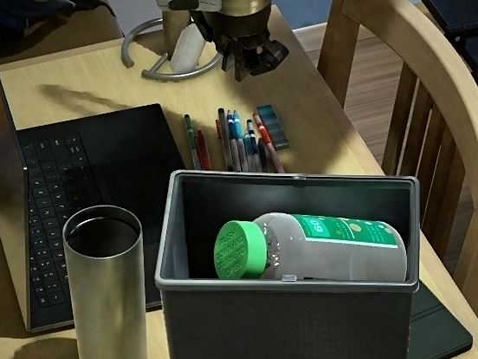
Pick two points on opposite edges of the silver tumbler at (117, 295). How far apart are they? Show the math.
Physical size ~ 7.5 cm
Opposite edges: (71, 297), (144, 294)
Size in pixels = sqrt((144 - 71)**2 + (297 - 294)**2) = 73 px
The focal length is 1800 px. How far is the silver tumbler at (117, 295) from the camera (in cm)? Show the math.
Distance = focal length * physical size / size in pixels = 1800 * 7.5 / 73 = 184.9 cm
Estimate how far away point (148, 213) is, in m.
2.087
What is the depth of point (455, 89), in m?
2.121
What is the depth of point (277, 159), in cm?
216.8
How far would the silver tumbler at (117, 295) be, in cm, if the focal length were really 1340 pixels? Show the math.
Distance = focal length * physical size / size in pixels = 1340 * 7.5 / 73 = 137.7 cm
